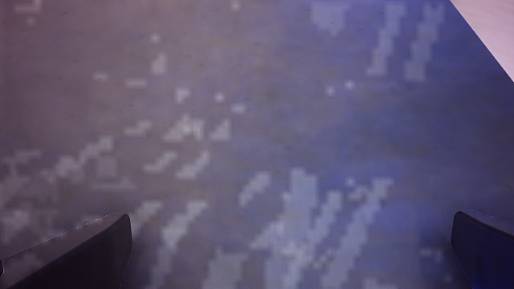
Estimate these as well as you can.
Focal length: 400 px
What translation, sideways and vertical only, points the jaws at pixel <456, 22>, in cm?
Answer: right by 9.3 centimetres and up by 5.5 centimetres
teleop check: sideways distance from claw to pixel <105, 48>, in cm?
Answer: left by 8.0 centimetres
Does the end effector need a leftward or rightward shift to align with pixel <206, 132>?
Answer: left
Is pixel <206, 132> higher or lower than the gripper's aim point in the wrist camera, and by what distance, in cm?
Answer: up by 1.6 centimetres
